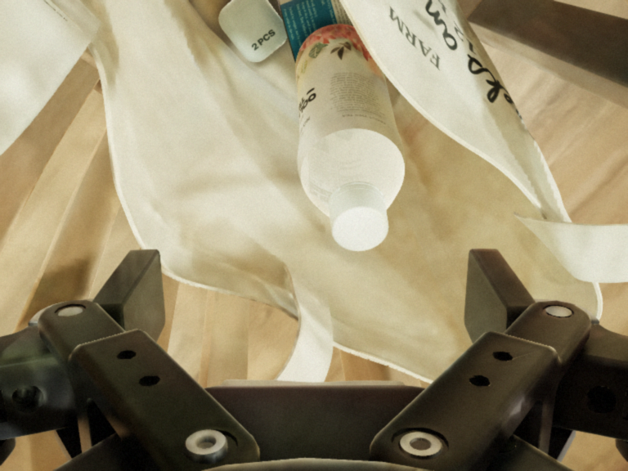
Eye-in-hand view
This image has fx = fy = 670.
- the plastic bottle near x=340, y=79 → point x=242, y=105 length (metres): 0.09
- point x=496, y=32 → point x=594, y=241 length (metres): 0.51
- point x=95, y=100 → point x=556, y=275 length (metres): 0.85
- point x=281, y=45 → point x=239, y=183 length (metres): 0.26
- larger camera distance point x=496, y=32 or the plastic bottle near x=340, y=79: point x=496, y=32
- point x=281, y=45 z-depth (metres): 0.58
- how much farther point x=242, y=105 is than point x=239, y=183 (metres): 0.12
